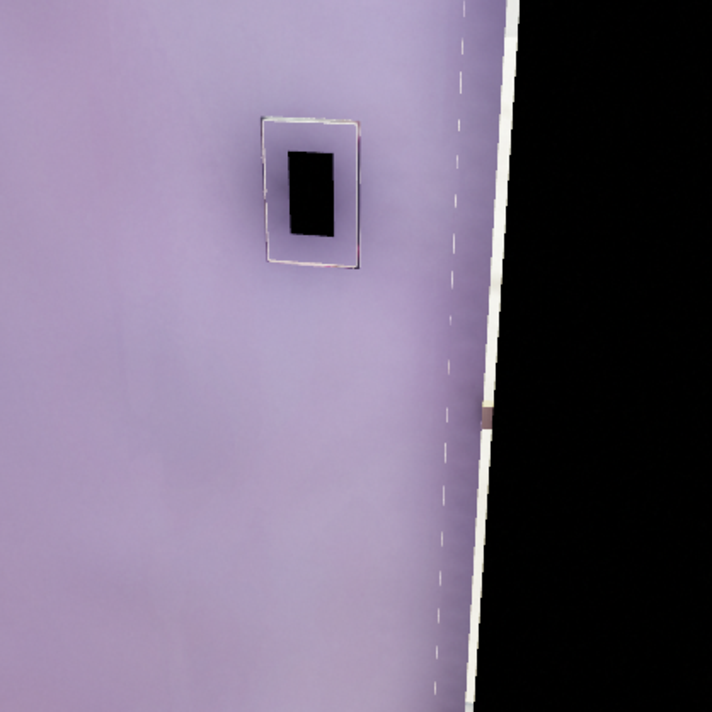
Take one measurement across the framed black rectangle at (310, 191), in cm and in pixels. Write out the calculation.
Real size ≈ 7.0 cm
Edges: (310, 151), (310, 235)
Apparent size = 235 - 151 = 84 px
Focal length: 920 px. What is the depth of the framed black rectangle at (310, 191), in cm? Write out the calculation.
Distance from the camera = focal length · real size / apparent size = 920 · 7.0 / 84 = 76.7 cm
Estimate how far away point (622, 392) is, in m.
0.689
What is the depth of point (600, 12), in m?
0.590
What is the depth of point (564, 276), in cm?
66.4
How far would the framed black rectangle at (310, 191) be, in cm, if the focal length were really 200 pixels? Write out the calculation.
Distance from the camera = focal length · real size / apparent size = 200 · 7.0 / 84 = 16.7 cm
